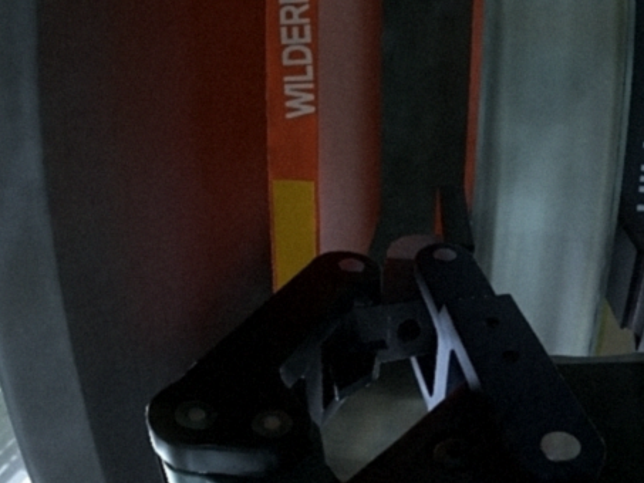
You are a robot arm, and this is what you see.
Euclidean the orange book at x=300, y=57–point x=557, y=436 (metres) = 0.11
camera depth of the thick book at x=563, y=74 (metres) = 0.13
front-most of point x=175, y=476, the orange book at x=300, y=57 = point x=175, y=476
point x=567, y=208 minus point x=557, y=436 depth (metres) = 0.07
